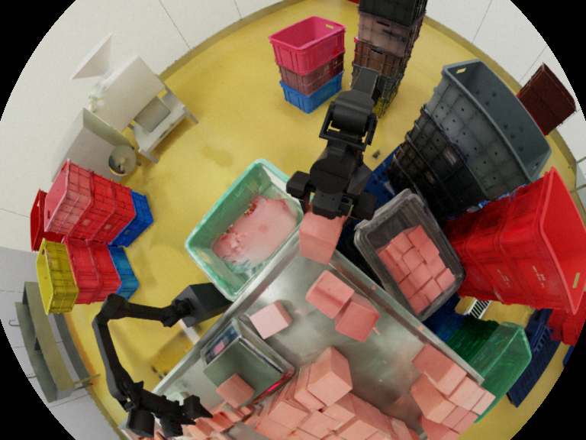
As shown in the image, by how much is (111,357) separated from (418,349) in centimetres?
95.6

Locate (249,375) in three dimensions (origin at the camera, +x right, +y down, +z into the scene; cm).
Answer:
(-13.9, 50.1, 55.2)

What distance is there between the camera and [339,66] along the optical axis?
1.473 m

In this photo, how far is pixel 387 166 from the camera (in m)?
1.428

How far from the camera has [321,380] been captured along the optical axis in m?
0.445

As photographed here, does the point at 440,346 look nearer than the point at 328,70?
Yes

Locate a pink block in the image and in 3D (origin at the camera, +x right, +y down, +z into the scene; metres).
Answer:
(275, 433), at (-0.055, 0.652, 0.416)

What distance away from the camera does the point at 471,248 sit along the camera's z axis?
2.489 feet

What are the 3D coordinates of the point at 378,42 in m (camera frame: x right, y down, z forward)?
(0.555, -1.146, 0.960)

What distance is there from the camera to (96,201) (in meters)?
1.084

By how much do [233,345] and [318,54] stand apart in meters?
1.746

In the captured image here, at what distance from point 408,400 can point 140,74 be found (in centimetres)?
263.3

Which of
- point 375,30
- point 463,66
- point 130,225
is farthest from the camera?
point 130,225

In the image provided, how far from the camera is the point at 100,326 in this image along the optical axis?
33.6 centimetres

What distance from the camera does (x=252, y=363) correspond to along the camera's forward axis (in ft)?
1.837

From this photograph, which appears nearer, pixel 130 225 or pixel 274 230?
pixel 274 230

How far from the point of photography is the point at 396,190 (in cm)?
138.3

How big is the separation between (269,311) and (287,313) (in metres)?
0.077
